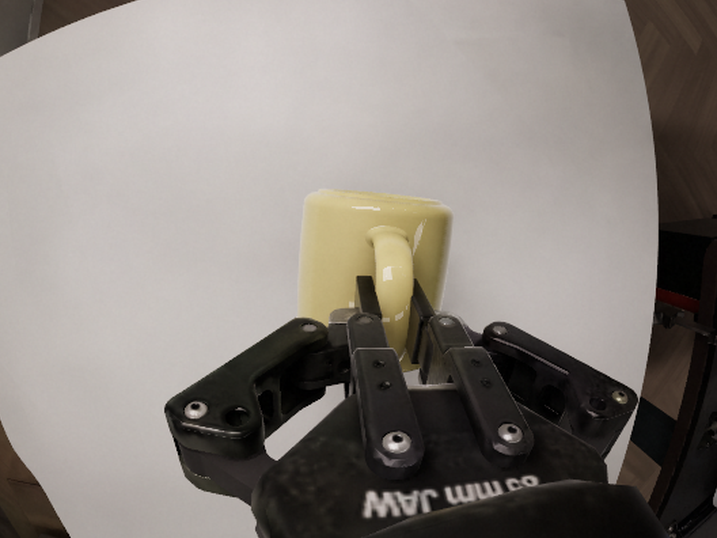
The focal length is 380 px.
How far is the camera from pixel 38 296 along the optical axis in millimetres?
294

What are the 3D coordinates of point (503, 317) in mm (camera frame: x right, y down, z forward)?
(131, 44, 329)

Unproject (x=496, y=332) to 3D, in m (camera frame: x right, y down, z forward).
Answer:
(0.047, 0.021, 0.123)

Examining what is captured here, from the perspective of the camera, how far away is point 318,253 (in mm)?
192

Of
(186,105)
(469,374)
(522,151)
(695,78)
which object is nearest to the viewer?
(469,374)

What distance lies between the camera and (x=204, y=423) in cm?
7.6

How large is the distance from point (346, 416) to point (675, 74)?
1775mm

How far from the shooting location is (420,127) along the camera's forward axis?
297 mm

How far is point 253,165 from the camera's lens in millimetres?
292

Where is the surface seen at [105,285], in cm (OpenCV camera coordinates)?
(-23.1, 1.7, 29.8)

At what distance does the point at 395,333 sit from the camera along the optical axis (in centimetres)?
15.1

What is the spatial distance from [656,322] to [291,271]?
463 millimetres

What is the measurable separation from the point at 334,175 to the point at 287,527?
0.884 ft

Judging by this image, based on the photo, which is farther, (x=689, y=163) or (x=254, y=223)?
(x=689, y=163)

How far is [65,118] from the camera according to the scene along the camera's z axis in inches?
10.57

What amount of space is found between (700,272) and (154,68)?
1.261 meters

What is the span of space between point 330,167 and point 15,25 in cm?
135.7

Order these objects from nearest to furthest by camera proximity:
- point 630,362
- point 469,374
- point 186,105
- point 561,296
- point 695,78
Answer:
point 469,374 < point 186,105 < point 561,296 < point 630,362 < point 695,78

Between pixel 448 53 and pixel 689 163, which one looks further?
pixel 689 163

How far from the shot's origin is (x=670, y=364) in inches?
48.43

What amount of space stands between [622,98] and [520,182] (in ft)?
0.538

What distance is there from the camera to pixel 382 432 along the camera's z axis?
7.4cm
